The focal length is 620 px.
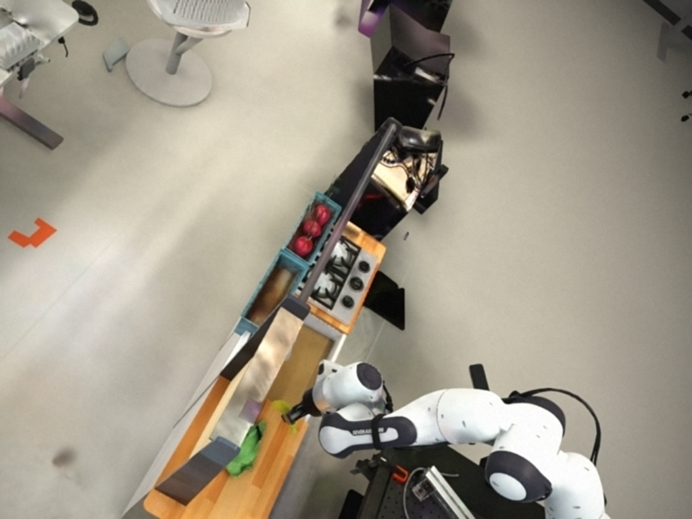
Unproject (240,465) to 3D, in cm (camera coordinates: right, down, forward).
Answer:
(-26.9, 52.6, 159.3)

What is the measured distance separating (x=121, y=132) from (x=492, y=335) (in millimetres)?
1923

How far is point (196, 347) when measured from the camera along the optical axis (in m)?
2.327

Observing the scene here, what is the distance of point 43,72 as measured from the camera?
2.596 metres

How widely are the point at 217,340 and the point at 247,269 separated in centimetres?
34.6

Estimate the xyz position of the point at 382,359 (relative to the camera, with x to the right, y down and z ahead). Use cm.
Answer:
(15.8, 43.0, 267.0)

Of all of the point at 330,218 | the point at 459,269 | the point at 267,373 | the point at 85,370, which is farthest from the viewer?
the point at 459,269

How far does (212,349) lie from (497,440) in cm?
141.6

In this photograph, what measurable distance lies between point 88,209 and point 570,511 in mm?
1988

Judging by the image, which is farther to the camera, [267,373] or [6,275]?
[6,275]

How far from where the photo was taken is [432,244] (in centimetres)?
313.0

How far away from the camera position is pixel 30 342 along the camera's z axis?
2078 millimetres

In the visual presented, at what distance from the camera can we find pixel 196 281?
2.456 m

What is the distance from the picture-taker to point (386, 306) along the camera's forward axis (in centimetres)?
279.9

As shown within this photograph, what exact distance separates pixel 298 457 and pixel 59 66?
1.896m

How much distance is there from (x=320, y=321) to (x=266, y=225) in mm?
887

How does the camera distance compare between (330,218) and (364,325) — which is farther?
(364,325)

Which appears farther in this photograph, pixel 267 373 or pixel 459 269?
pixel 459 269

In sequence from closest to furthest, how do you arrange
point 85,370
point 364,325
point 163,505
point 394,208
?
point 163,505
point 85,370
point 394,208
point 364,325

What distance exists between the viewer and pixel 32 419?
1.973m

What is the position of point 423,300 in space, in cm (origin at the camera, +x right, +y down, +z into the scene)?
(36.4, 19.2, 293.0)

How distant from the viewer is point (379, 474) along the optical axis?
1633mm

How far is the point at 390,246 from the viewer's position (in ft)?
9.837
